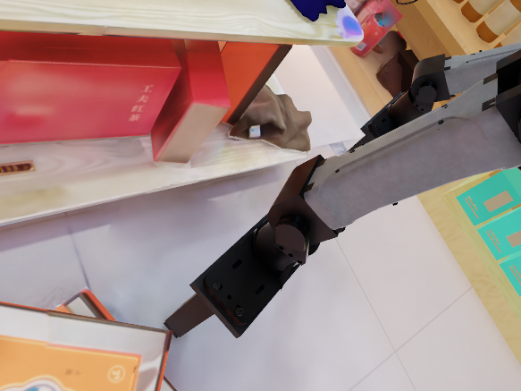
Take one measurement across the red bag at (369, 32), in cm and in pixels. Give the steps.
Physical span ~ 21.6 cm
Edges: (353, 50), (394, 6)
Span in the image = sqrt((394 - 353)**2 + (50 - 6)**2) = 60 px
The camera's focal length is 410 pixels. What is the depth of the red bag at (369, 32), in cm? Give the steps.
Depth = focal length * physical span / span in the image = 410 * 21.6 / 60 = 147.6 cm
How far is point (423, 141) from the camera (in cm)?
31.9
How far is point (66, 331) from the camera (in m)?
0.505
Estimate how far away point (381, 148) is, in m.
0.353
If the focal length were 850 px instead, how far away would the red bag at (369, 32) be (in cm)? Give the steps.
Depth = focal length * physical span / span in the image = 850 * 21.6 / 60 = 306.0 cm
